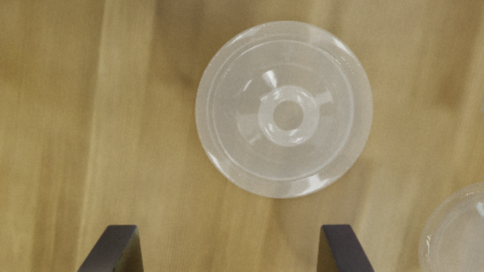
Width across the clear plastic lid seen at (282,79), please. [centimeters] 9.2
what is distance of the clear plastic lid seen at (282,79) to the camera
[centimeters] 15.9
